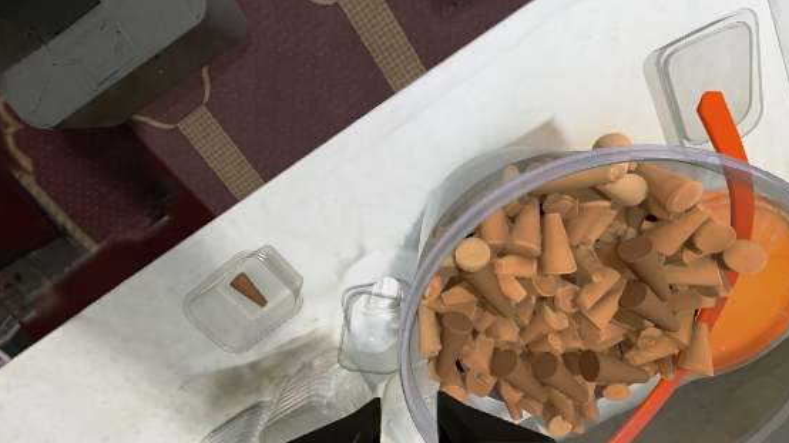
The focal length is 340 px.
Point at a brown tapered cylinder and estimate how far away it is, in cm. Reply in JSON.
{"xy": [452, 345], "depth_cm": 18.1}
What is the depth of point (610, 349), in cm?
23.4
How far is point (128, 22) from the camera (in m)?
0.683
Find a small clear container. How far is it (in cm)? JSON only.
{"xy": [237, 312], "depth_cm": 35.0}
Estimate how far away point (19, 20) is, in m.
0.609
